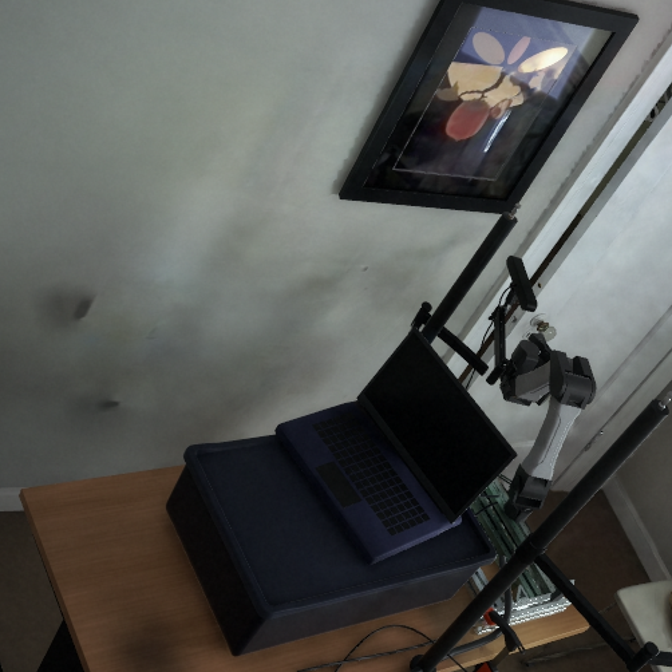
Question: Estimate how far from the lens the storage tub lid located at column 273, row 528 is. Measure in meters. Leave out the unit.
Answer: 2.44

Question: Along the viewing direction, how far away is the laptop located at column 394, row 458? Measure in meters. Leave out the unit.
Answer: 2.67

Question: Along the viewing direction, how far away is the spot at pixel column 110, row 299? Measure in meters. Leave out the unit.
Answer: 2.91

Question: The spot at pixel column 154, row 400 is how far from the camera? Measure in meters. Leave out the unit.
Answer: 3.26

